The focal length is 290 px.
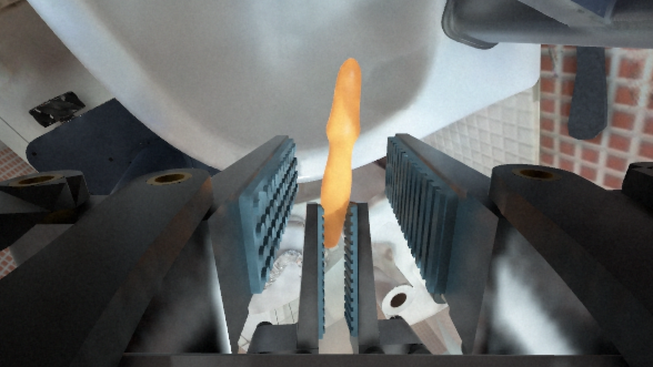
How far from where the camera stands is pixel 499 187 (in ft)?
0.134

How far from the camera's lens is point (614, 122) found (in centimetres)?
24.4

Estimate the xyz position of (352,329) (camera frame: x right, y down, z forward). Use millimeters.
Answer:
(12, 66, 131)

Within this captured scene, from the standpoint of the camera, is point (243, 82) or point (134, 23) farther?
point (243, 82)

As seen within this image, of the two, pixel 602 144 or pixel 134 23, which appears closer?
pixel 134 23

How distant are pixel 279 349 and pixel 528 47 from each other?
0.309 meters

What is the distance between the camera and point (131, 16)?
0.203m

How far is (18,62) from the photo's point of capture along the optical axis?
3.239 feet

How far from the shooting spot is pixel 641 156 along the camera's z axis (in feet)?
0.783

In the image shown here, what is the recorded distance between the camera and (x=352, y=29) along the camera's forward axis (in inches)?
11.82

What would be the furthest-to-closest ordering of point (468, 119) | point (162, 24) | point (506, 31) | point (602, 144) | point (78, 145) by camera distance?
point (78, 145) > point (468, 119) > point (602, 144) > point (162, 24) > point (506, 31)

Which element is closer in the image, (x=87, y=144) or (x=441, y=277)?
(x=441, y=277)

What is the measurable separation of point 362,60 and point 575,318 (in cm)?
28.7

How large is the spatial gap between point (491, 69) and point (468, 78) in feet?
0.077

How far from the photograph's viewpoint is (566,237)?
2.6cm

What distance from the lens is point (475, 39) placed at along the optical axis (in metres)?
0.238

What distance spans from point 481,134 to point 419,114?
0.193m

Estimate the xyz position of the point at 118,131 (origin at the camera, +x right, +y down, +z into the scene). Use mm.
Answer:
(-645, -161, 921)

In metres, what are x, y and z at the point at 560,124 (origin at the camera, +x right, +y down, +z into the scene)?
(0.232, -0.058, 0.291)

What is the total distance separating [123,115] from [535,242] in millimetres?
1108

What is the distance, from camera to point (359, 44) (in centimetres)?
29.6

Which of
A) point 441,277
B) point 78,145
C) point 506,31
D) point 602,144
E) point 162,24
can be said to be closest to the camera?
point 441,277
